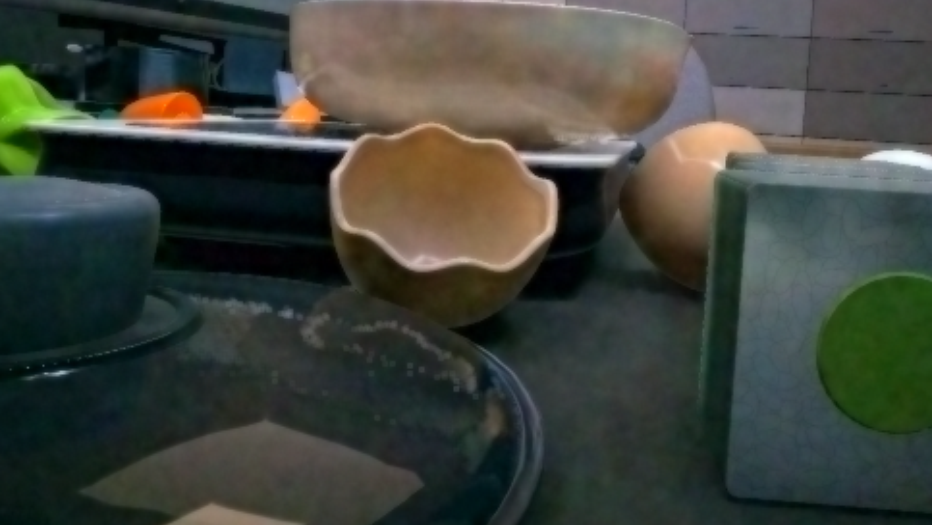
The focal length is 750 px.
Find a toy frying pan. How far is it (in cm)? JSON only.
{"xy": [433, 47], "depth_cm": 17.1}
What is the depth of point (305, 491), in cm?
6.1
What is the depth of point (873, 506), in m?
0.084
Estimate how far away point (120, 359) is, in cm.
7.5
